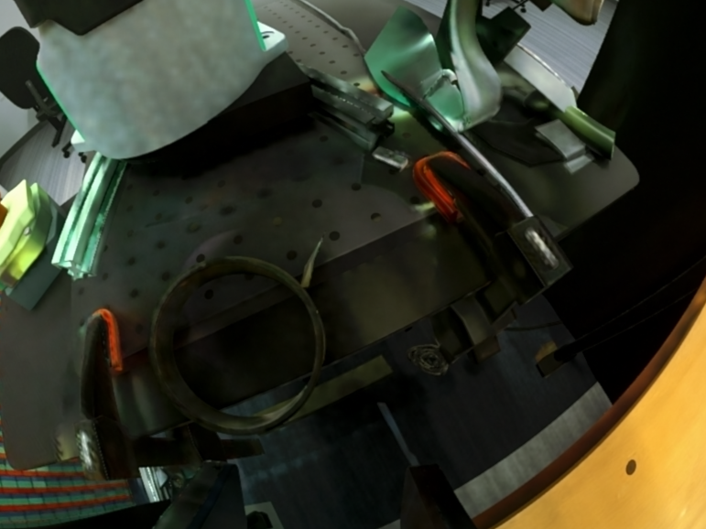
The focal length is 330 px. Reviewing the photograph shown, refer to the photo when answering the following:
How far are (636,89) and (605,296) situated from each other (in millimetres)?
564

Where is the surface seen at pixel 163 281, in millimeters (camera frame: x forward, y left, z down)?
(174, 113, 10)

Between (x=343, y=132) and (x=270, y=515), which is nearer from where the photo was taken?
(x=343, y=132)

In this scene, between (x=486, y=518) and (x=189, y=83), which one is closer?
(x=486, y=518)

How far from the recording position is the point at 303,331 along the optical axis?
6.59 inches

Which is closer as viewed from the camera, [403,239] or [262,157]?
[403,239]

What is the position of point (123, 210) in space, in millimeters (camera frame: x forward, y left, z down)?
(206, 175, -43)

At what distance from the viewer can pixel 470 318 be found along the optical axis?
8.26 inches

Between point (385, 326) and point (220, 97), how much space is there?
0.163 meters

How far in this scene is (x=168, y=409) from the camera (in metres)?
0.151

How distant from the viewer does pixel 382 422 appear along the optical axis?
0.890 metres

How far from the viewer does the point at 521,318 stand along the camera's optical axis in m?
0.995

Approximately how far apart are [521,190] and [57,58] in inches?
11.90

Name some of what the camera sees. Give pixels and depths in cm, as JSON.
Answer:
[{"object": "stop button", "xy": [38, 221], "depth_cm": 17.0}, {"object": "tape roll", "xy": [164, 359], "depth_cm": 13.9}]

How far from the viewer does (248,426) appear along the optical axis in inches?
5.23

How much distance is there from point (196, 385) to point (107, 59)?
0.185 meters

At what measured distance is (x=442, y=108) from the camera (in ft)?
0.630

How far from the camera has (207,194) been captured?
0.201m
